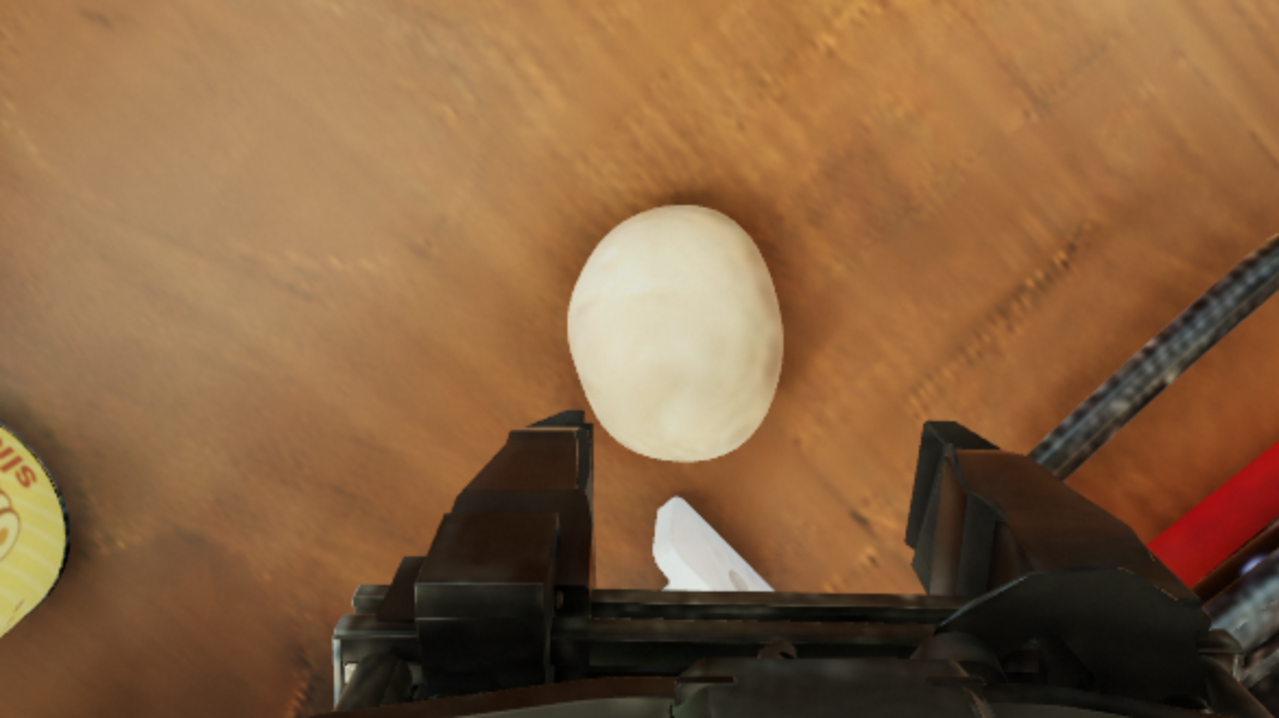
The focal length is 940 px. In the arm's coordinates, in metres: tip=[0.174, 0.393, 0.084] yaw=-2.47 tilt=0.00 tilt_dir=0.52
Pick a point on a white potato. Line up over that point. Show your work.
White potato: at (699, 315)
Where the gripper would land: (737, 371)
Error right in the image: about -0.008 m
Error up in the image: about 0.013 m
Image right, in the arm's axes = (cos(yaw), sin(yaw)) = (cos(-2.47), sin(-2.47)) = (-0.783, -0.622)
Image up, in the arm's axes = (-sin(yaw), cos(yaw)) = (0.622, -0.783)
Move = error right * image right + error up * image up = -0.008 * (-0.783, -0.622) + 0.013 * (0.622, -0.783) = (0.014, -0.005) m
Target = tip + move = (0.174, 0.393) + (0.014, -0.005) = (0.188, 0.388) m
Distance to move = sqrt(0.014^2 + (-0.005)^2) = 0.015 m
Already lined up (within 0.02 m)? 0.015 < 0.02, so yes
